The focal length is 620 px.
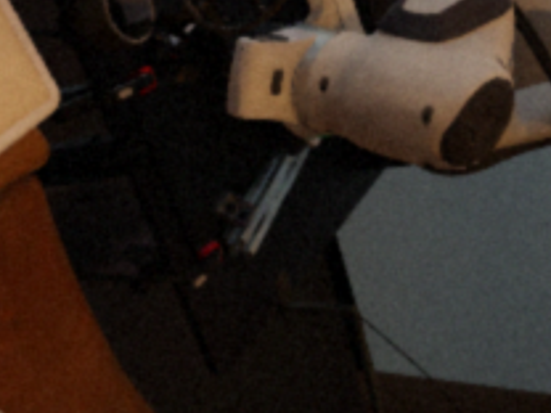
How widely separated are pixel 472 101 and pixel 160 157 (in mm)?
465

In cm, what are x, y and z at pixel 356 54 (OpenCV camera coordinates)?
(6.0, -11.8, 48.2)

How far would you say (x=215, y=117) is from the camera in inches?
35.74

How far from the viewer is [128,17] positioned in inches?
30.31

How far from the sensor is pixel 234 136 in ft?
3.10

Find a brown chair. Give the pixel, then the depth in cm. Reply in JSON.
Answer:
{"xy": [30, 342], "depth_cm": 70.6}

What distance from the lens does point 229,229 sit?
908 mm

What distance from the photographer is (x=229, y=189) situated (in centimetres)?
92.6

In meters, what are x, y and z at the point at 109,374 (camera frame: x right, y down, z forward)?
(-0.220, 0.220, 0.802)

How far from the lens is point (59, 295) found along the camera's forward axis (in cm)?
73.8

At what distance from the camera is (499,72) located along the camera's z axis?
447 mm

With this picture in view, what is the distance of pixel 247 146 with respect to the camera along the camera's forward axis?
972 mm
